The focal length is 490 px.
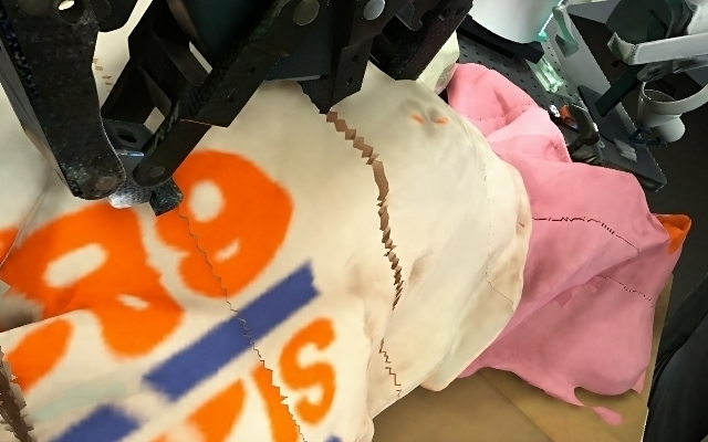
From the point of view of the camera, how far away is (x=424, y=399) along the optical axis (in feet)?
0.691

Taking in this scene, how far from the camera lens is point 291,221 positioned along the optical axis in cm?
15.0

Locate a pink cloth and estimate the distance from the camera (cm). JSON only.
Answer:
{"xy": [579, 298], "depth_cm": 24.9}

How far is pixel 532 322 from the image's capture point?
244mm

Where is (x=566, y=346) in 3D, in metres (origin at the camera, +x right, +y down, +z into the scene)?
(0.107, 0.063, 0.243)

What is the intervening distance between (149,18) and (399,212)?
0.091 metres

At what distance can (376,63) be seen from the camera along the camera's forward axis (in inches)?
6.85

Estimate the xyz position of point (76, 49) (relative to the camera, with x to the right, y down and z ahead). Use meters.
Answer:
(-0.049, -0.031, 0.087)

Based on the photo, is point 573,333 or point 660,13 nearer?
point 573,333

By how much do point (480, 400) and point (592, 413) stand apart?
0.067 meters

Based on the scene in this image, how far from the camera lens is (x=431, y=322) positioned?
192 mm

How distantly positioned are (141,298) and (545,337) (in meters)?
0.193

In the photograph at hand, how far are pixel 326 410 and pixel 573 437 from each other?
0.150 meters

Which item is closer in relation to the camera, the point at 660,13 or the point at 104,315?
the point at 104,315

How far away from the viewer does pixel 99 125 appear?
103mm

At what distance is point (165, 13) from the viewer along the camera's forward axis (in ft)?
0.398

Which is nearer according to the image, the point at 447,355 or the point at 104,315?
the point at 104,315

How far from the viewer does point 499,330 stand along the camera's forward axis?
204 mm
